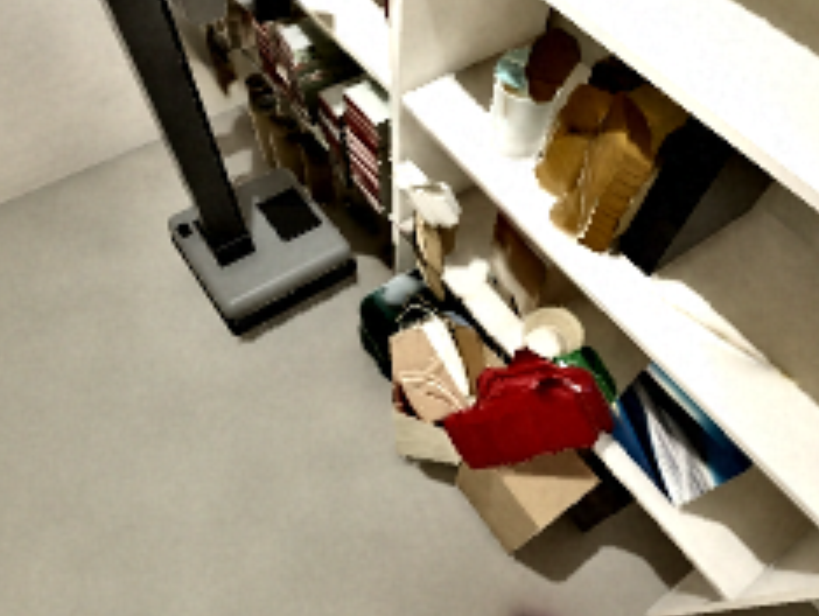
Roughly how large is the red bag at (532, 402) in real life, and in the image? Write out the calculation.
Actual span ≈ 34.9 cm
Edge pixels: (444, 422), (597, 388)
Span in the image = √((597 - 444)² + (422 - 388)²) = 157 px
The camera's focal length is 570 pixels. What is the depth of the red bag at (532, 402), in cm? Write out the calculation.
Depth = focal length · actual span / span in the image = 570 · 34.9 / 157 = 126.7 cm
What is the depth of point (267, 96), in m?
2.100
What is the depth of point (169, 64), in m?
1.271
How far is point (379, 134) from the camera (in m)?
1.348
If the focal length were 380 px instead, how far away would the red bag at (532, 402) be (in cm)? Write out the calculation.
Depth = focal length · actual span / span in the image = 380 · 34.9 / 157 = 84.5 cm
